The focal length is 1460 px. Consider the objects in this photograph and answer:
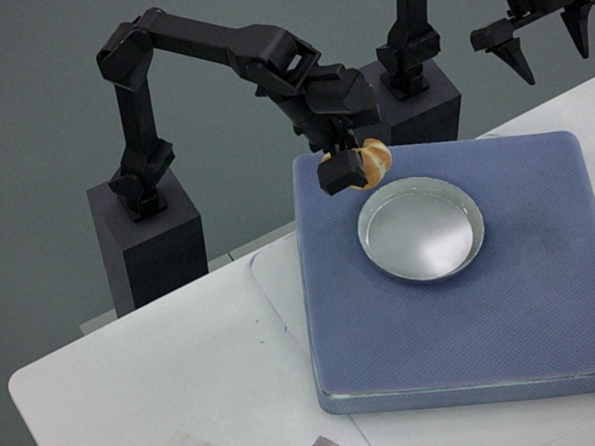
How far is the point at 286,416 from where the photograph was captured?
2001mm

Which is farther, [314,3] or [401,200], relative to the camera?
[314,3]

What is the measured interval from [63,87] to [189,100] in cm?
30.1

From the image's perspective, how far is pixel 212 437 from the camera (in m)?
1.99

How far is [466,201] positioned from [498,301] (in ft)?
0.55

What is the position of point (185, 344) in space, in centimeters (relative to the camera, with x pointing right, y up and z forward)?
(-16.0, -17.3, 207.4)

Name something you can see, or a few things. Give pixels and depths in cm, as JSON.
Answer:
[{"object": "plate", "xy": [438, 230], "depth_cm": 210.5}]

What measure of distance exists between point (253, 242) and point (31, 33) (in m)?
0.86

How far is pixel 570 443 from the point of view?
6.448 feet

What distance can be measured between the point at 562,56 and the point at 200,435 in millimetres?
1769

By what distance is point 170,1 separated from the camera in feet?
11.73

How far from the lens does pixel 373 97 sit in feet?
6.48

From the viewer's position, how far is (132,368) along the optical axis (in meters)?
2.05

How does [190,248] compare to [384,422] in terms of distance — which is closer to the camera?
[384,422]

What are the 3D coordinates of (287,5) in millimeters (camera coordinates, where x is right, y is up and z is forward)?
(-24, 531, 3555)

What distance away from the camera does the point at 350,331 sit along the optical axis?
2.02 m

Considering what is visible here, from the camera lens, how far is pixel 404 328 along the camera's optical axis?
201.4 cm

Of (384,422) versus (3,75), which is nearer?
(384,422)
